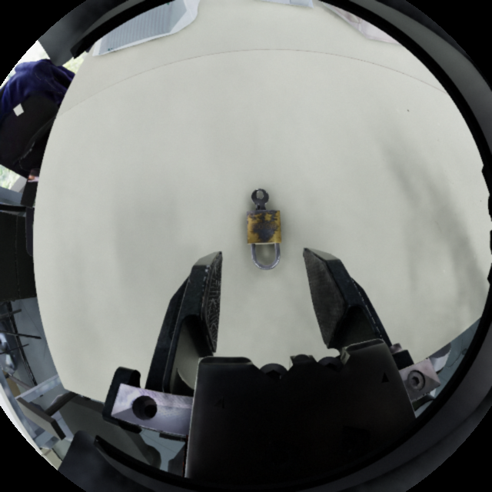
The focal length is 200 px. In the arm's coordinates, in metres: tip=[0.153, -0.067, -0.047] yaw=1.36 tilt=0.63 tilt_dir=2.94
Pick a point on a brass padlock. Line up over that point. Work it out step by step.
Brass padlock: pixel (267, 225)
Spot straight below the gripper: (259, 255)
Error right in the picture ~ 0.006 m
Error up in the picture ~ 0.021 m
Picture right, in the arm's axes = (cos(yaw), sin(yaw)) = (cos(1.36), sin(1.36)) = (0.209, 0.978)
Picture up, in the arm's axes = (-sin(yaw), cos(yaw)) = (-0.978, 0.209)
Move = error right * picture right + error up * picture up = 0.006 * (0.209, 0.978) + 0.021 * (-0.978, 0.209) = (-0.019, 0.010) m
Target = tip + move = (0.153, -0.067) + (-0.019, 0.010) = (0.134, -0.057) m
Length of the move = sqrt((-0.019)**2 + 0.010**2) = 0.021 m
Lined up before the move (within 0.02 m)? 0.021 >= 0.02, so no
